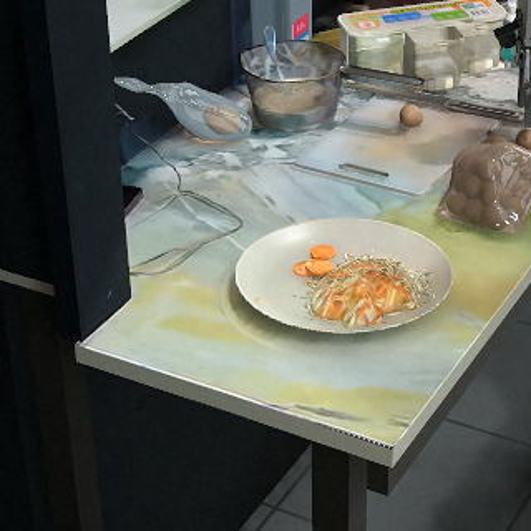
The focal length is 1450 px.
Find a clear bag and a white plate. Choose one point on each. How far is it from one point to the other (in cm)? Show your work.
Clear bag: at (199, 118), depth ~ 201.2 cm
White plate: at (352, 236), depth ~ 182.9 cm
Difference in the image plane ~ 24.9 cm
Depth difference = 201.2 - 182.9 = 18.3 cm
Straight-line distance = sqrt(difference in the image plane**2 + depth difference**2) = sqrt(24.9**2 + 18.3**2) = 30.9 cm
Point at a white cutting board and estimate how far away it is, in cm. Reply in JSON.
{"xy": [375, 153], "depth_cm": 202.6}
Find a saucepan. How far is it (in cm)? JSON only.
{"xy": [282, 112], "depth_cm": 208.6}
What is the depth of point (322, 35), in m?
2.369
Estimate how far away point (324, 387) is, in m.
1.580
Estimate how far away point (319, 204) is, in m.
1.925
